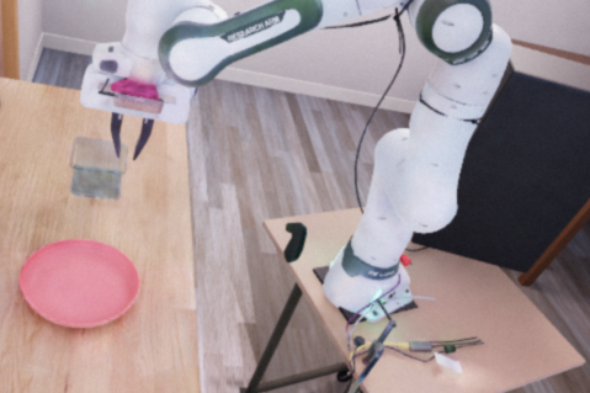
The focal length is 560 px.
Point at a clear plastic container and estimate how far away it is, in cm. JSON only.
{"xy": [91, 181], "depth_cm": 110.5}
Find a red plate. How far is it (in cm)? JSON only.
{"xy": [65, 280], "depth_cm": 96.1}
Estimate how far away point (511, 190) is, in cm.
134.7
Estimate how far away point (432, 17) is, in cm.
79.1
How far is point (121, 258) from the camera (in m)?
1.005
